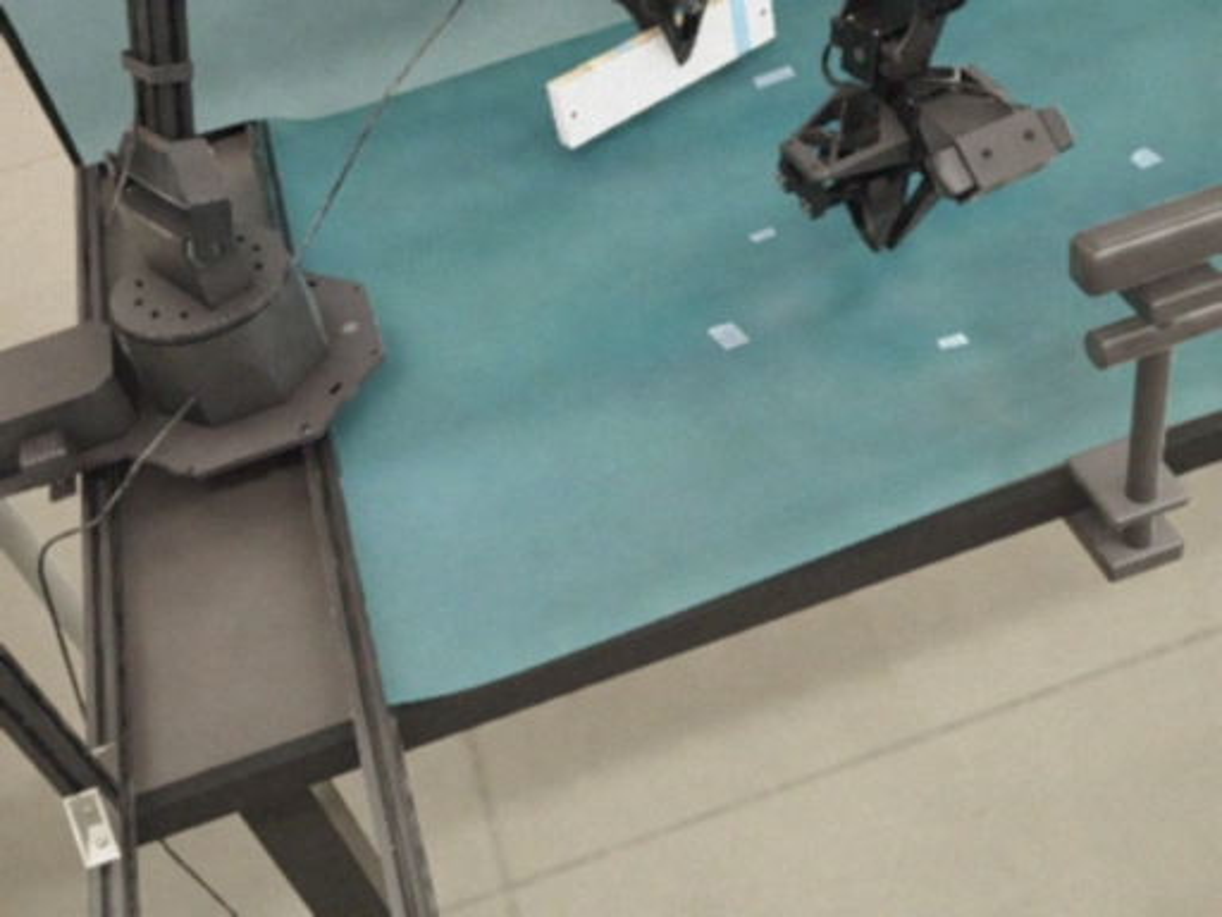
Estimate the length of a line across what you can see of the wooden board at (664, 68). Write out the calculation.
Real span ≈ 5.6 cm
Edge pixels: (645, 33), (676, 90)
Span in the image = sqrt((676 - 645)^2 + (90 - 33)^2) = 65 px
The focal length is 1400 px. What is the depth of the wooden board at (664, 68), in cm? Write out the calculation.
Depth = focal length * real span / span in the image = 1400 * 5.6 / 65 = 120.6 cm
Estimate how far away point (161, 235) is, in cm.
89.6
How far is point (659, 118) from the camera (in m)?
1.20
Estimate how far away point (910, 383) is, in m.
0.92
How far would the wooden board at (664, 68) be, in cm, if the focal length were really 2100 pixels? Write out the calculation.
Depth = focal length * real span / span in the image = 2100 * 5.6 / 65 = 180.9 cm
